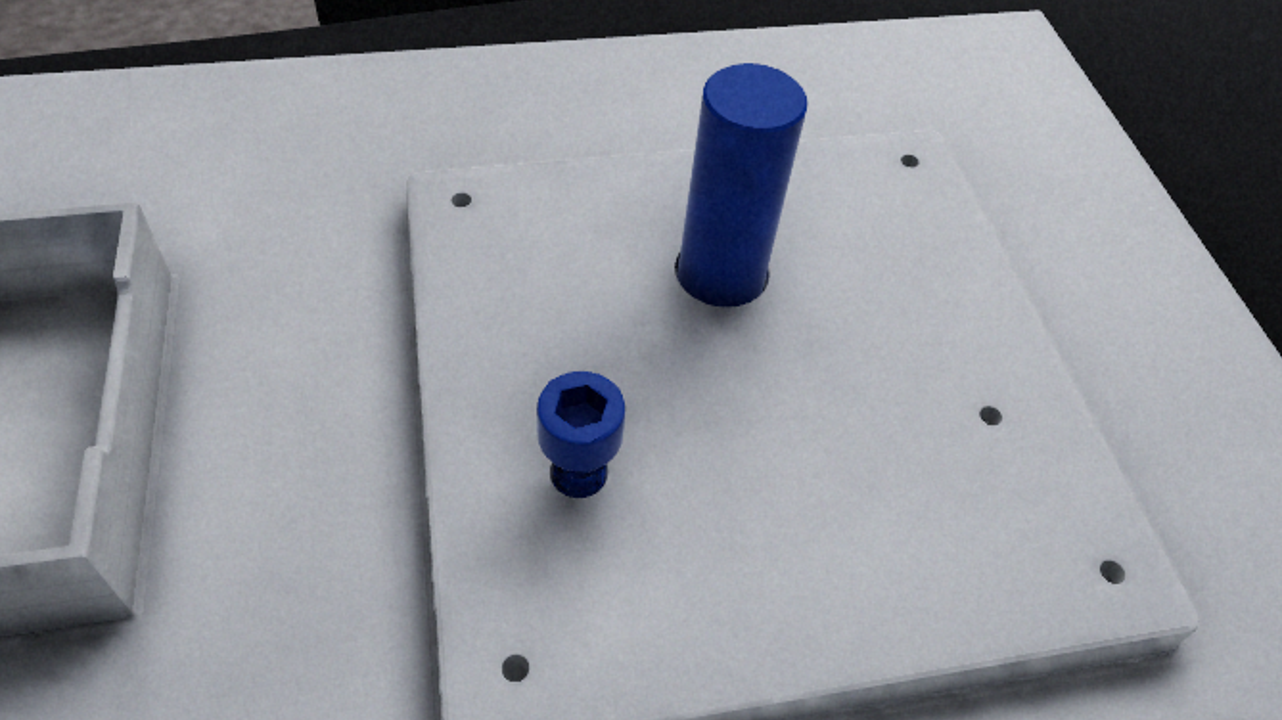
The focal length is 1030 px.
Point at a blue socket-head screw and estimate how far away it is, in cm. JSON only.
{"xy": [583, 414], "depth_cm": 15.0}
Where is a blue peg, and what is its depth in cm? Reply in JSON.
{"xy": [725, 159], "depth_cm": 15.8}
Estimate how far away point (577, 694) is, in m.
0.140
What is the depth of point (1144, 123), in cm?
24.5
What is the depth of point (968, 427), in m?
0.171
